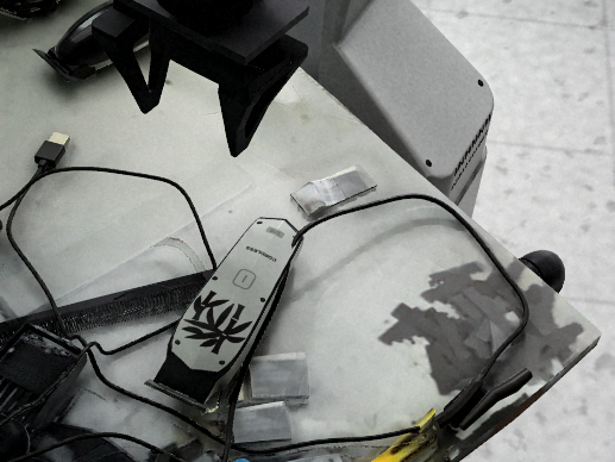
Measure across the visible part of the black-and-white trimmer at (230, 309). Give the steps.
Real span ≈ 4.3 cm
Edges: (198, 292), (260, 326)
Apparent span = √((260 − 198)² + (326 − 292)²) = 71 px
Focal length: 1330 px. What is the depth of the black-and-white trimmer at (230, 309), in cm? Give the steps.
Depth = focal length × real span ÷ apparent span = 1330 × 4.3 ÷ 71 = 80.5 cm
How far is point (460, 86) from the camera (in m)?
1.90
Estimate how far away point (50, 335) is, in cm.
81.6
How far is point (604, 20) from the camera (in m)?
2.58
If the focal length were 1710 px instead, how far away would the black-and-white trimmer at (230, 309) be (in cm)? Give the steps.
Depth = focal length × real span ÷ apparent span = 1710 × 4.3 ÷ 71 = 103.6 cm
